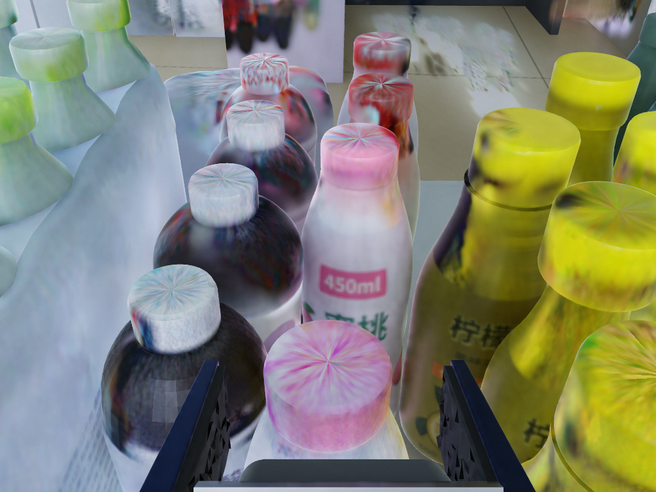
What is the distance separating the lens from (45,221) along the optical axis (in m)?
0.228

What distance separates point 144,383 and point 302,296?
0.400ft

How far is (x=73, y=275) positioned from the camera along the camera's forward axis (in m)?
0.228

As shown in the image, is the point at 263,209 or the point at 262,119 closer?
the point at 263,209

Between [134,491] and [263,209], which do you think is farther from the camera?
[263,209]

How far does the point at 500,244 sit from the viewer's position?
0.270m

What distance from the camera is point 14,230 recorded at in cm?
22.6

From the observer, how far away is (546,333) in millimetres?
234

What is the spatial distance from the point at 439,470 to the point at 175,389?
165 millimetres

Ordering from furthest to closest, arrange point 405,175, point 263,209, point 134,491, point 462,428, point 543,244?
point 405,175
point 263,209
point 134,491
point 543,244
point 462,428

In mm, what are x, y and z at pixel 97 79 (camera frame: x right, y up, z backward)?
(-123, 89, -327)

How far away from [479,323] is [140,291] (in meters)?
0.155

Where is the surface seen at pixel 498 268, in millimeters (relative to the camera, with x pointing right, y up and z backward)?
(76, -10, -275)

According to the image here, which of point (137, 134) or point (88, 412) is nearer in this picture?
point (88, 412)

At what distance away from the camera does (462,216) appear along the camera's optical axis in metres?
0.282

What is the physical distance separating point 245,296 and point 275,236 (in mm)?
32

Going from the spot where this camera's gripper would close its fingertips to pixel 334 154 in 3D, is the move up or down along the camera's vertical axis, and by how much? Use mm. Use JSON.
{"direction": "up", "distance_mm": 84}

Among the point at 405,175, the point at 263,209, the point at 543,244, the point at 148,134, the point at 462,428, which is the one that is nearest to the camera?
the point at 462,428

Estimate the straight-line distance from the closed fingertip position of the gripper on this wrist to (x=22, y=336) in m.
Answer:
0.103

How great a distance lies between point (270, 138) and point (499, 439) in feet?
0.775

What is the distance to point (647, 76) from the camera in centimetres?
38.0

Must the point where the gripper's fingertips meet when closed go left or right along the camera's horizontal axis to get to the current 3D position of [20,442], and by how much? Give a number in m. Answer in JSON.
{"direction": "left", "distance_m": 0.097}

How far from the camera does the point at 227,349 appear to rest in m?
0.226

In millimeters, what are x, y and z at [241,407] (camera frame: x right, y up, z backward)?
(-32, -60, -227)

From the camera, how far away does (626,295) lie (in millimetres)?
204

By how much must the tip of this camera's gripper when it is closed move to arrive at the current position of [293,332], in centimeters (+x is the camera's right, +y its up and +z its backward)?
(-1.2, 1.8, -1.1)

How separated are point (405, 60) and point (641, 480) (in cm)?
28.8
